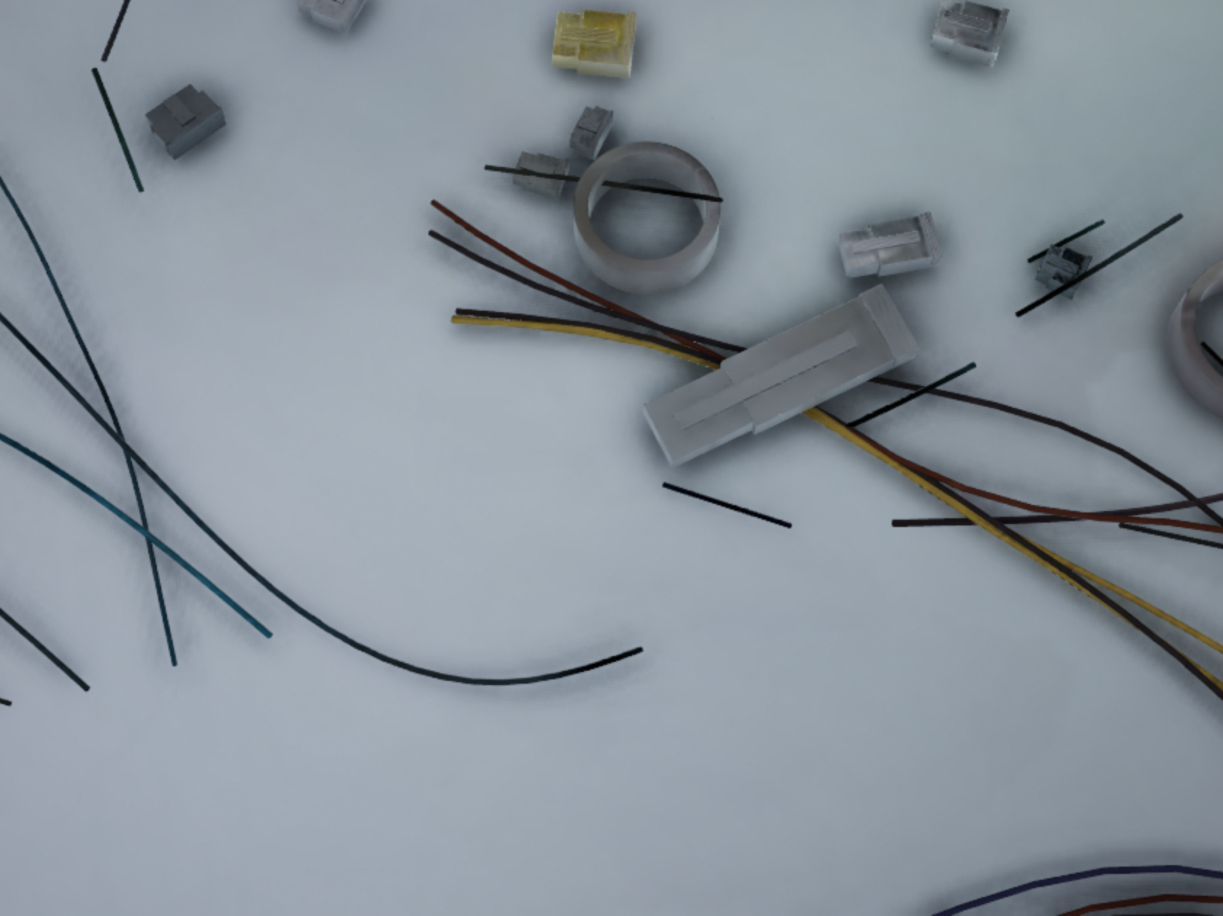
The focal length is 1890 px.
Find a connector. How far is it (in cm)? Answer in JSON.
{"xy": [831, 346], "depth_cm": 56.1}
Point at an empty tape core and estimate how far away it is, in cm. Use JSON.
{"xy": [651, 156], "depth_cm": 58.2}
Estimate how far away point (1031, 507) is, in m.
0.554
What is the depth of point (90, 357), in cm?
55.7
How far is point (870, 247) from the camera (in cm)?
58.1
